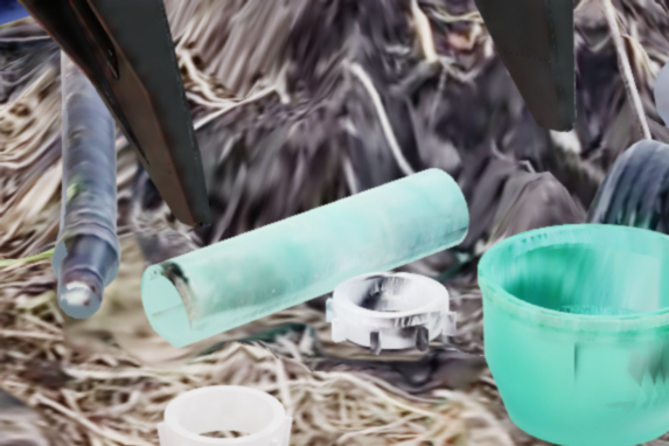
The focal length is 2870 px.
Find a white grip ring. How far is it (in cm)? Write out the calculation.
Location: (363, 290)
Edges: (327, 316), (448, 309)
Size in pixels = √((448 - 327)² + (316 - 309)²) = 121 px
Actual size ≈ 3.9 cm
Depth = focal length · actual size / size in pixels = 2870 · 3.9 / 121 = 92.5 cm
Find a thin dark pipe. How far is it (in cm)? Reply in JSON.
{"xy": [81, 291], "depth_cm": 85.6}
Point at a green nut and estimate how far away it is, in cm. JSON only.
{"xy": [636, 345], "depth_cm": 79.5}
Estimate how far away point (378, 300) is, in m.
0.891
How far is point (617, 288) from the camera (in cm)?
85.4
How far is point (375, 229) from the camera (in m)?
0.894
